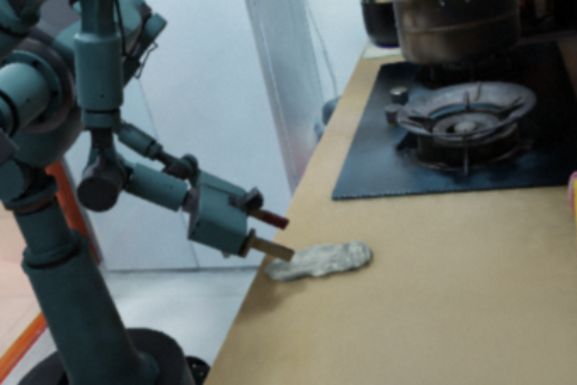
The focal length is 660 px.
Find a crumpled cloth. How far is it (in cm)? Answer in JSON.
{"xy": [303, 259], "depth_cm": 100.9}
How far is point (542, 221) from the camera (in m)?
0.986
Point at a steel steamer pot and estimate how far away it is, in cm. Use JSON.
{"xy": [430, 30], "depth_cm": 143.6}
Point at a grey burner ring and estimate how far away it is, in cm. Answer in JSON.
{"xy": [483, 93], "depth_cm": 129.1}
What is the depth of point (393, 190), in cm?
116.2
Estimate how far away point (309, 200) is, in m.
1.222
